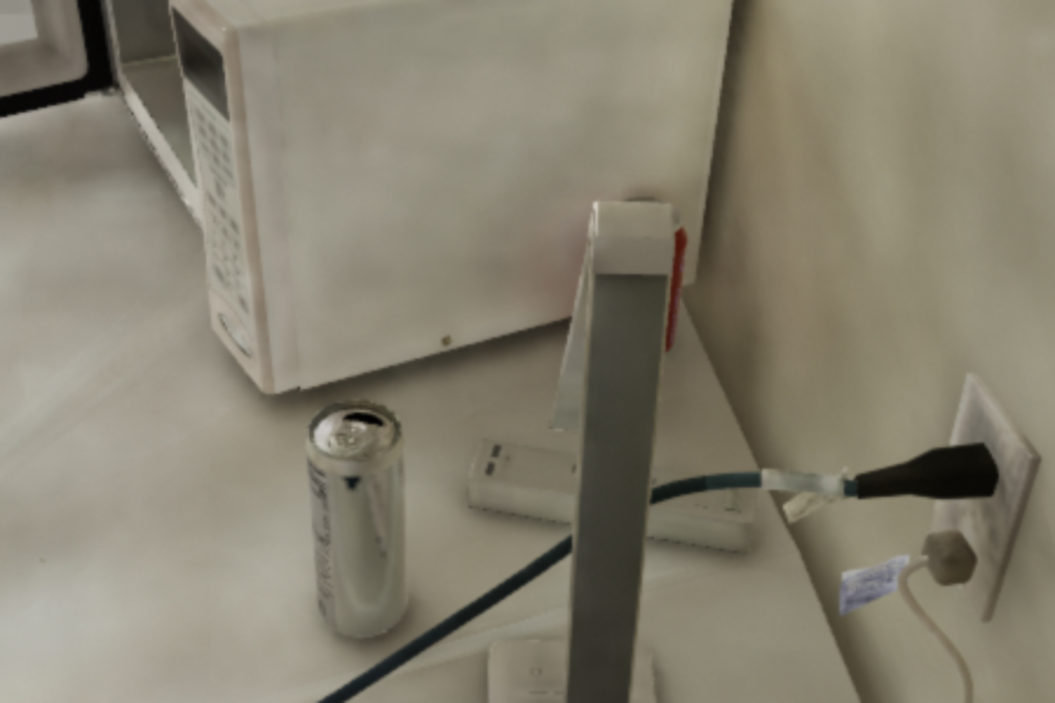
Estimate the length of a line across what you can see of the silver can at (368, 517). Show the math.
Real span ≈ 5.5 cm
Endpoints: (312, 518), (405, 517)
Span in pixels = √((405 − 312)² + (518 − 517)²) = 93 px
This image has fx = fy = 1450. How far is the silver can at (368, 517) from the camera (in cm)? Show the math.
Depth = focal length × real span / span in pixels = 1450 × 5.5 / 93 = 85.8 cm
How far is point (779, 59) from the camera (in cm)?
102.2
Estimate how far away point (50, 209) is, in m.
1.28
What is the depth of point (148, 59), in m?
1.40
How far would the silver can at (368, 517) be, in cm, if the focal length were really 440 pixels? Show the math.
Depth = focal length × real span / span in pixels = 440 × 5.5 / 93 = 26.0 cm
